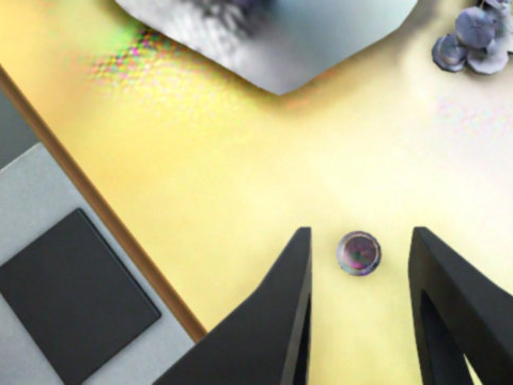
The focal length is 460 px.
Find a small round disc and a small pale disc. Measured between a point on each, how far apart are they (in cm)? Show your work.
Small round disc: pixel (353, 250), depth: about 12.9 cm
Small pale disc: pixel (486, 58), depth: about 14.2 cm
Offset across the image: about 7.2 cm
Depth offset = 14.2 - 12.9 = 1.3 cm
Distance = sqrt(offset across the image^2 + depth offset^2) = sqrt(7.2^2 + 1.3^2) = 7.3 cm
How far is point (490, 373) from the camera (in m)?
0.063
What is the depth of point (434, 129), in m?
0.143
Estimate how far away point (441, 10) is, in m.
0.152
